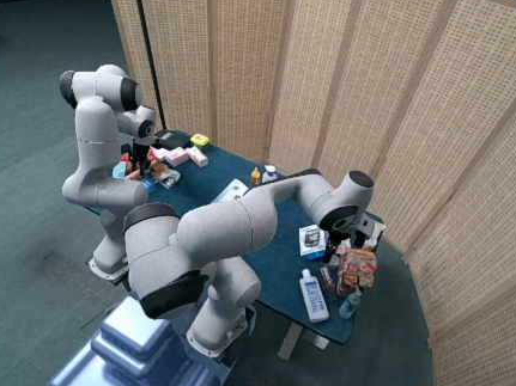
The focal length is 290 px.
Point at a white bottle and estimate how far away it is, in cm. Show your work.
Pixel: (315, 305)
Endpoints: (305, 269), (320, 321)
Span in the image = √((320 − 305)² + (321 − 269)²) = 54 px
Real span ≈ 21.7 cm
Depth = focal length × real span ÷ span in the image = 290 × 21.7 ÷ 54 = 116.5 cm
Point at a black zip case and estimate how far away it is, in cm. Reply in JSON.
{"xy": [169, 139], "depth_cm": 170.9}
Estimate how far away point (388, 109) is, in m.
1.859
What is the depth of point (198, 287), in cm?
51.4
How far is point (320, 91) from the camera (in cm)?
210.6
